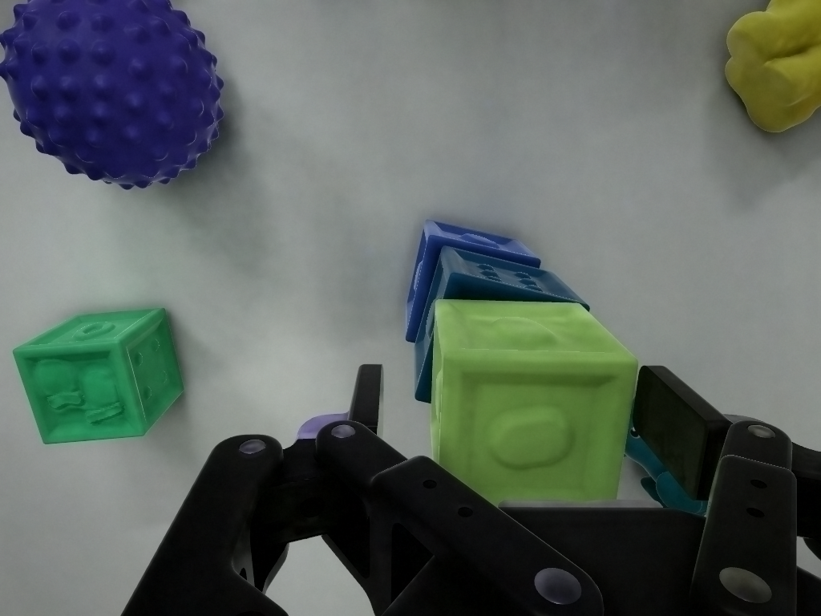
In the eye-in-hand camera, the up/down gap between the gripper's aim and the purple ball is 8.9 cm up.
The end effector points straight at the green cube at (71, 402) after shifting 19.9 cm left and 5.3 cm down.
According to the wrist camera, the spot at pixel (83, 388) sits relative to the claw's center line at 4.6 cm down.
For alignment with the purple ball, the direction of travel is left.
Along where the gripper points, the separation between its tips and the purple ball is 6.3 cm.
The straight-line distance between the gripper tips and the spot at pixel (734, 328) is 21.5 cm.
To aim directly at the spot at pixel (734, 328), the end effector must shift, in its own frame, down.
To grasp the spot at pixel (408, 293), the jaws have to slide left.
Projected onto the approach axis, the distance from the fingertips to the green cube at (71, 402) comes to 8.8 cm.
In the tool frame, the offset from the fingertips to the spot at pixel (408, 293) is 2.9 cm left, 1.1 cm down and 13.9 cm forward.
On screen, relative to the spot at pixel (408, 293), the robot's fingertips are lower.
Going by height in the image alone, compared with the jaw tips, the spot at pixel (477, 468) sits lower.
